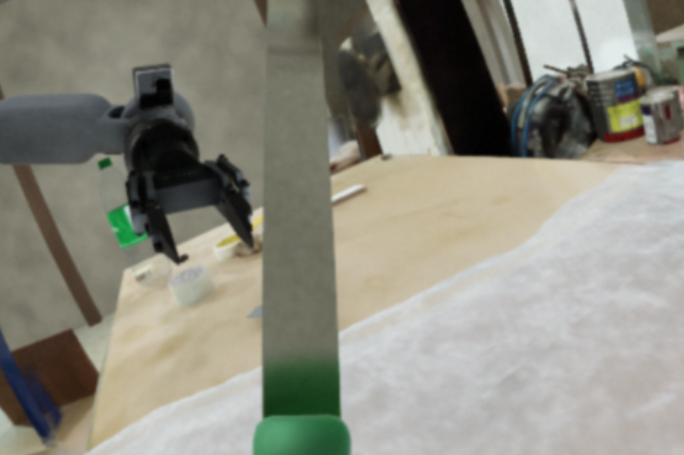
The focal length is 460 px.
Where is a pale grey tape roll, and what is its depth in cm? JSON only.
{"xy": [181, 289], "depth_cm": 80.7}
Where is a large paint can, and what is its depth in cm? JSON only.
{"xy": [608, 101], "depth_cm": 99.5}
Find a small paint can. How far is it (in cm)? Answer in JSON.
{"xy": [665, 110], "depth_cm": 83.1}
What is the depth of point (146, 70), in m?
0.424
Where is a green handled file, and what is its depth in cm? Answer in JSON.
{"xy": [308, 446], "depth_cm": 9.7}
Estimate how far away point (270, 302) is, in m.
0.123
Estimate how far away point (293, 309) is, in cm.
12.2
